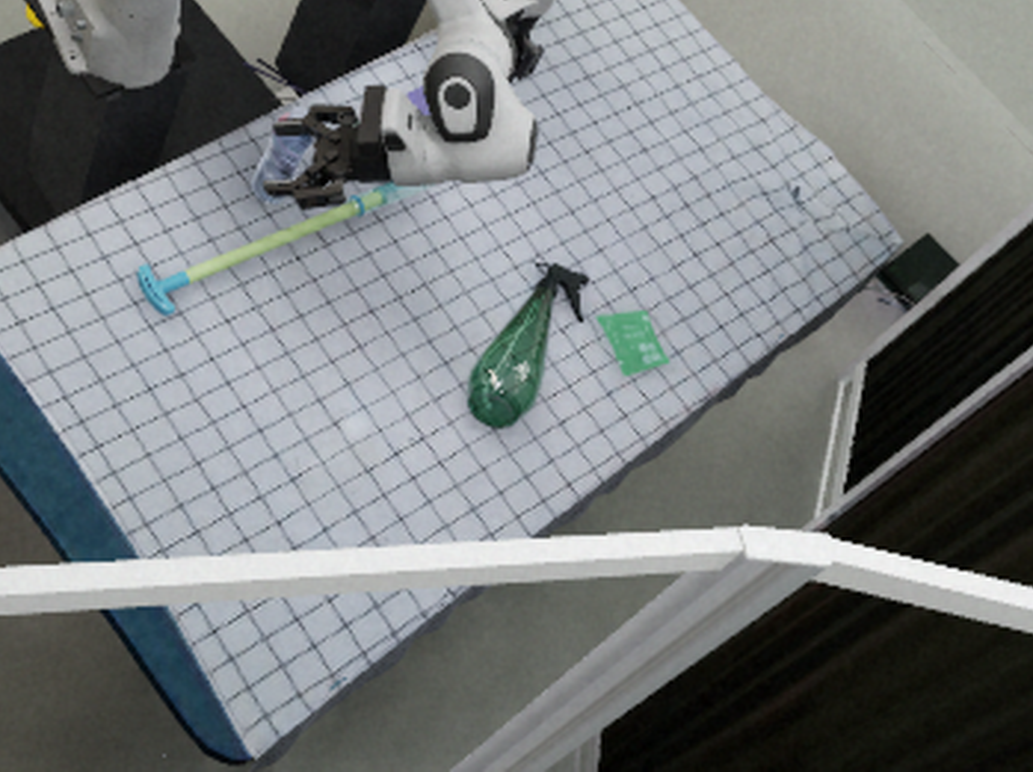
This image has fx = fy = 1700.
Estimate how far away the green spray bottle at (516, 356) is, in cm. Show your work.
Actual size ≈ 8.6 cm
Edges: (488, 343), (544, 370)
Size in the image = √((544 - 488)² + (370 - 343)²) = 62 px
Depth = focal length × actual size / size in the image = 1700 × 8.6 / 62 = 235.8 cm
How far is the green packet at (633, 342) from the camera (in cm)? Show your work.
Actual size ≈ 9.1 cm
Edges: (621, 314), (645, 369)
Size in the image = √((645 - 621)² + (369 - 314)²) = 60 px
Depth = focal length × actual size / size in the image = 1700 × 9.1 / 60 = 257.8 cm
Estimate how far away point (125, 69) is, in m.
2.419
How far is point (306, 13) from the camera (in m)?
2.888
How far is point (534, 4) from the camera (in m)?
2.318
